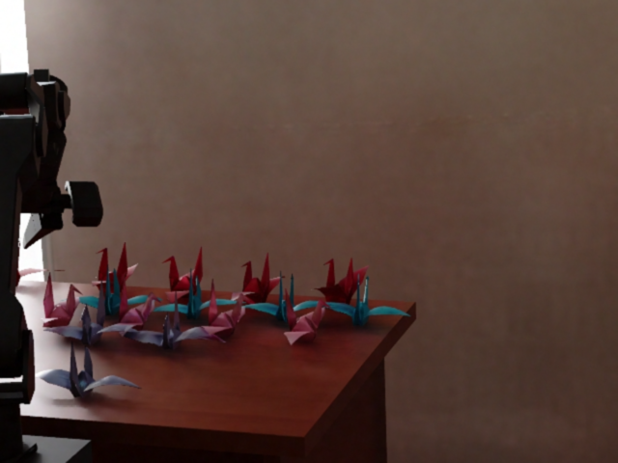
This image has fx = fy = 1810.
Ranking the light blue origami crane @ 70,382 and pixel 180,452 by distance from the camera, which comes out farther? Pixel 180,452.
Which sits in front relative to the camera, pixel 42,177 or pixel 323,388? Pixel 323,388.
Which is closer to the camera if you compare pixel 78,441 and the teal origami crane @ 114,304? Pixel 78,441.
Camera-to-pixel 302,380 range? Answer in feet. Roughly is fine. 6 feet.
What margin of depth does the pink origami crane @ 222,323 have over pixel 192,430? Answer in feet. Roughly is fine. 1 foot.
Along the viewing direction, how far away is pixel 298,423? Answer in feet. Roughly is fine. 6 feet.
